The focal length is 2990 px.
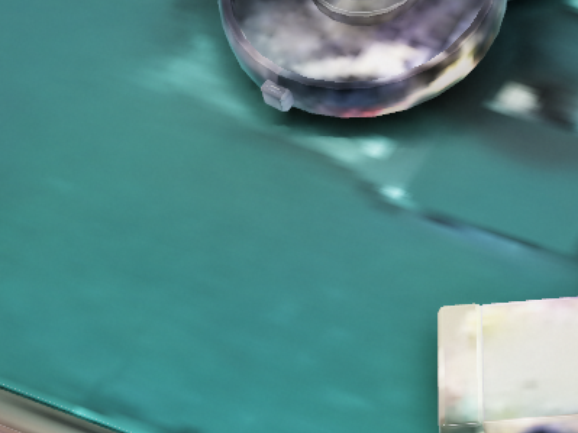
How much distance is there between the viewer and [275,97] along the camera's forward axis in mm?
469

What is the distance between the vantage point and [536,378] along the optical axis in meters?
0.423

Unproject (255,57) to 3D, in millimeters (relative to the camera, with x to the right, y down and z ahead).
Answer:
(-5, -25, 471)

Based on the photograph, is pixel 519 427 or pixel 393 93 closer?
pixel 519 427

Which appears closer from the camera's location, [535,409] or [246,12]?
[535,409]

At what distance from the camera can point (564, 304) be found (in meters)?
0.432

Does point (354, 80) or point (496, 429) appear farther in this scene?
point (354, 80)

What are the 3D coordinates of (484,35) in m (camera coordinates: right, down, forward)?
(0.031, -0.028, 0.470)

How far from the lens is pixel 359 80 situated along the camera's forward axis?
0.469m

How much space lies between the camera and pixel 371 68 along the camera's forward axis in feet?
1.542

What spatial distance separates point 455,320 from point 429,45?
2.22 inches

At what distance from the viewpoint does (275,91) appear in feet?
1.540

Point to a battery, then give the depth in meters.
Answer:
(525,384), 0.423 meters

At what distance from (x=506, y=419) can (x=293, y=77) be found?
0.076 m

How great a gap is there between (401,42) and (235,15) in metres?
0.028

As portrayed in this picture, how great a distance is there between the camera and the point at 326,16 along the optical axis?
477 mm

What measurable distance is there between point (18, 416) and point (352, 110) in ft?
0.254

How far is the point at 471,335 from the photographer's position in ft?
1.413
